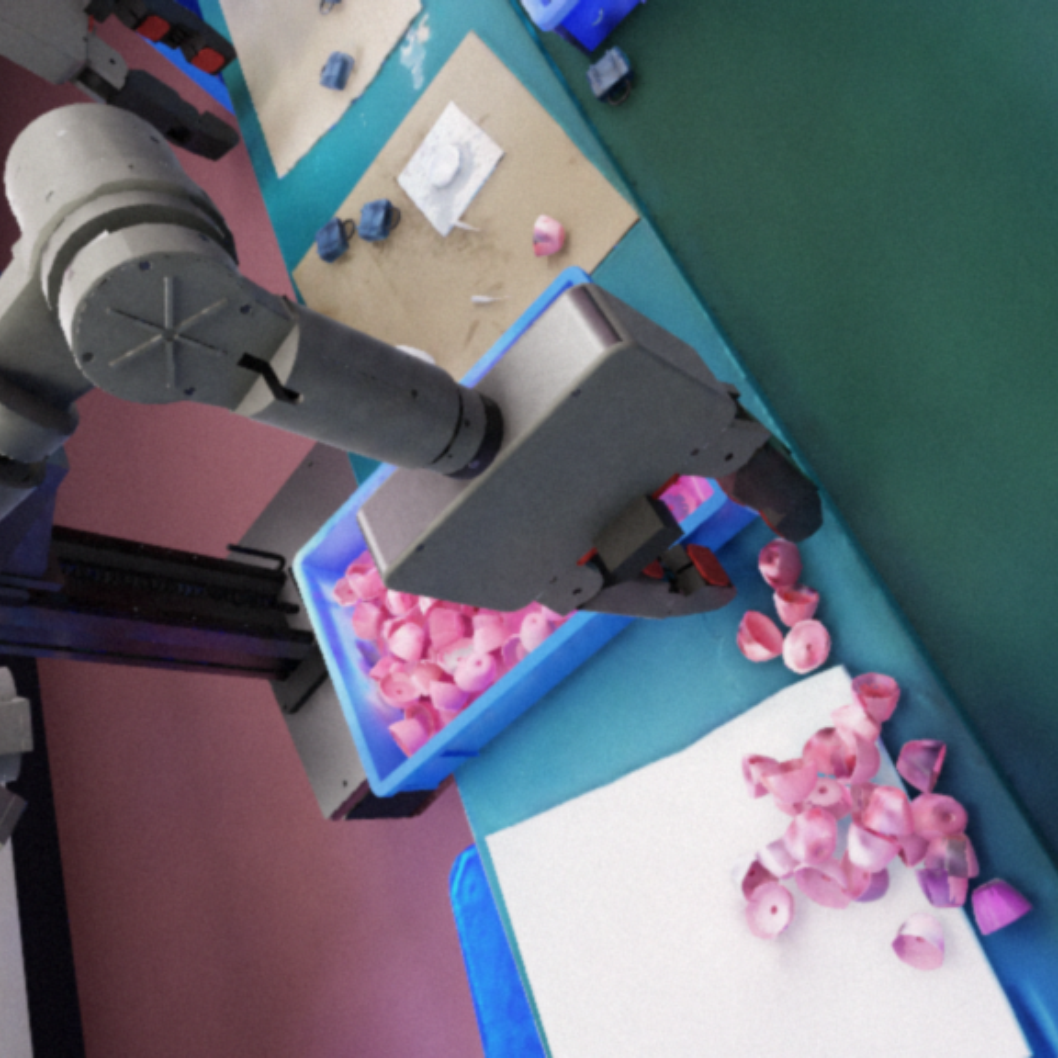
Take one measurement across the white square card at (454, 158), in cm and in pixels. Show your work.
Physical span: about 10.4 cm
Opposite edges: (418, 208), (478, 127)
Apparent span = sqrt((478 - 418)^2 + (208 - 127)^2) = 101 px
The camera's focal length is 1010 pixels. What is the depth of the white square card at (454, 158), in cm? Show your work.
Distance from the camera = focal length * physical span / apparent span = 1010 * 10.4 / 101 = 104.0 cm
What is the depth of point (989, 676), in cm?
66.0
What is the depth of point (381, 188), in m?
1.124
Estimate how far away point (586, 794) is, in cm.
79.8
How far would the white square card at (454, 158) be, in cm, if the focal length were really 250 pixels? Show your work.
Distance from the camera = focal length * physical span / apparent span = 250 * 10.4 / 101 = 25.7 cm
